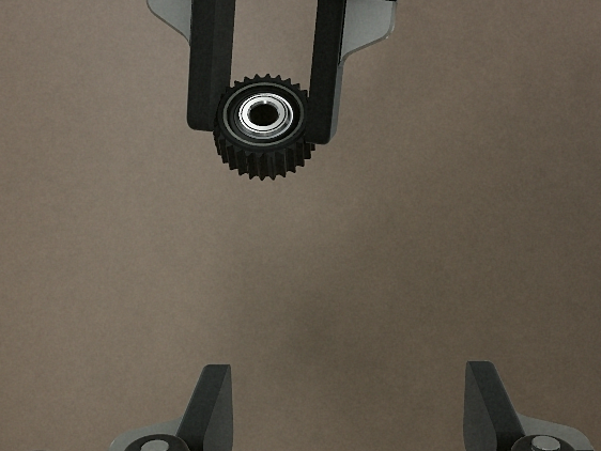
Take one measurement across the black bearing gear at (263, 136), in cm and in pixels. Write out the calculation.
True size: about 2.9 cm
Opposite edges: (255, 74), (269, 176)
Apparent size = sqrt((269 - 255)^2 + (176 - 74)^2) = 103 px
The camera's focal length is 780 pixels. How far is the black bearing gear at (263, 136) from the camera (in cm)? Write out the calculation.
Depth = focal length * true size / apparent size = 780 * 2.9 / 103 = 22.0 cm
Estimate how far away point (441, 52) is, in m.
0.34
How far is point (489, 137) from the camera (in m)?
0.31
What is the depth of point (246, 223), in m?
0.29
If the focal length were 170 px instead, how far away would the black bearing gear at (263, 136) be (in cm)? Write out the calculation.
Depth = focal length * true size / apparent size = 170 * 2.9 / 103 = 4.8 cm
